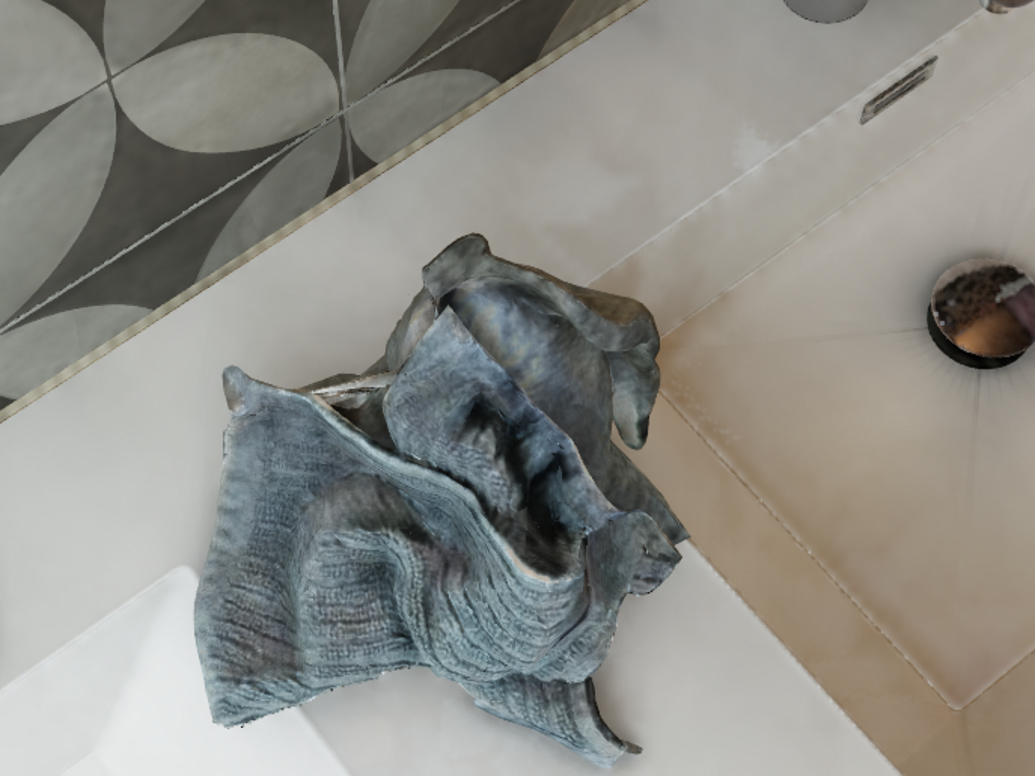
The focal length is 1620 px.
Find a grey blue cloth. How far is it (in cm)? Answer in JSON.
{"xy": [415, 540], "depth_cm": 69.8}
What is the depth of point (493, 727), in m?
0.742
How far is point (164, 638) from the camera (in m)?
0.804
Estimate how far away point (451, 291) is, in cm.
70.3
